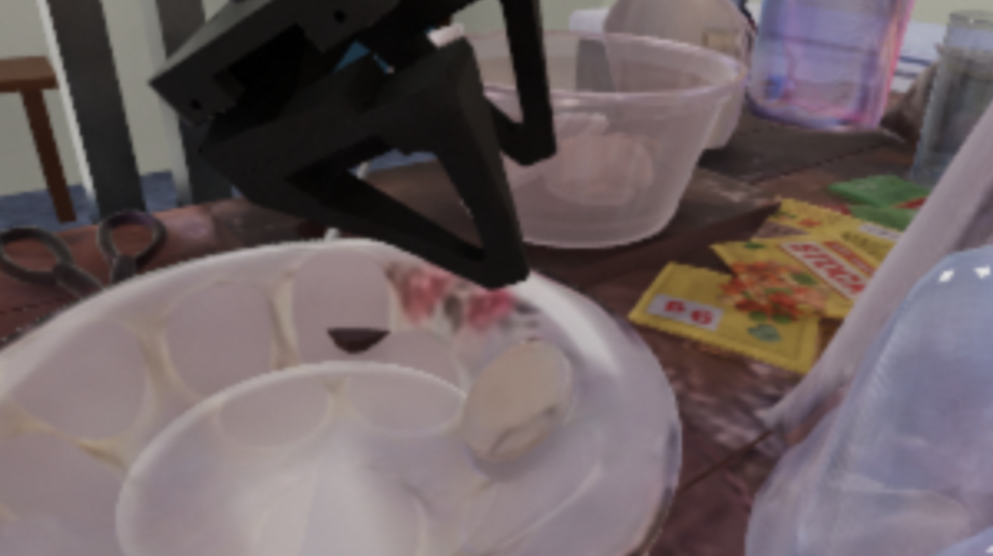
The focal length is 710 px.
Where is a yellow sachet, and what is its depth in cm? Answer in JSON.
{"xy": [839, 223], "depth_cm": 42.6}
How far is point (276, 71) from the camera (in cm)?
17.9
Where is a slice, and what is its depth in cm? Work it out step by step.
Location: (518, 382)
Endpoints: (470, 448), (563, 354)
Size in the image = sqrt((563 - 470)^2 + (448 - 354)^2) = 132 px
Real size ≈ 4.5 cm
Distance from the camera = focal length * real size / size in the image = 710 * 4.5 / 132 = 24.2 cm
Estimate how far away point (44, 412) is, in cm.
22.0
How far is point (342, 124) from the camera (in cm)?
15.3
